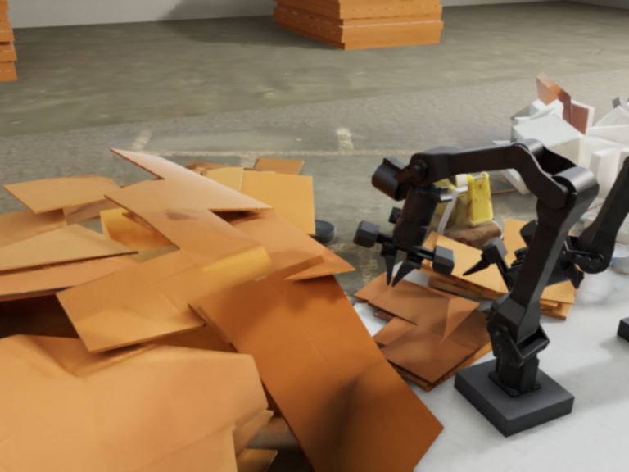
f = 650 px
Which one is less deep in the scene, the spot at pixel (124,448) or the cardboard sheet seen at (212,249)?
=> The nearer one is the spot at pixel (124,448).
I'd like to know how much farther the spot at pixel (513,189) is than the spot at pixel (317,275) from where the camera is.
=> About 989 mm.
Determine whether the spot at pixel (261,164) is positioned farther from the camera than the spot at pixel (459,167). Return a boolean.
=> True
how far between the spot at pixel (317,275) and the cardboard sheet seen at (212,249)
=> About 180 mm apart.
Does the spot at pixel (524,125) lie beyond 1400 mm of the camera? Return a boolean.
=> True
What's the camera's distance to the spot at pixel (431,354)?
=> Maybe 1222 mm.
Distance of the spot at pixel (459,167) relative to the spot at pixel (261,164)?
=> Roughly 1307 mm in a straight line.
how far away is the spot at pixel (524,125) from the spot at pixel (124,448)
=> That's roughly 1653 mm.
